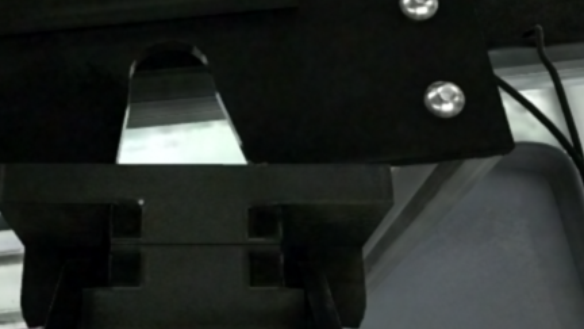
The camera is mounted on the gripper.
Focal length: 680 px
Question: Quick check: fingertips to the long cable seen at 576,146, along the approach axis, how far in m? Use a full sentence.
Answer: The forward distance from the fingertips along the gripper's axis to the long cable seen at 576,146 is 0.33 m.

Question: Is the long cable seen at 576,146 left or right of the gripper, and by how much in m? Use a full sentence.
Answer: Relative to the jaws, the side-to-side position of the long cable seen at 576,146 is 0.29 m right.

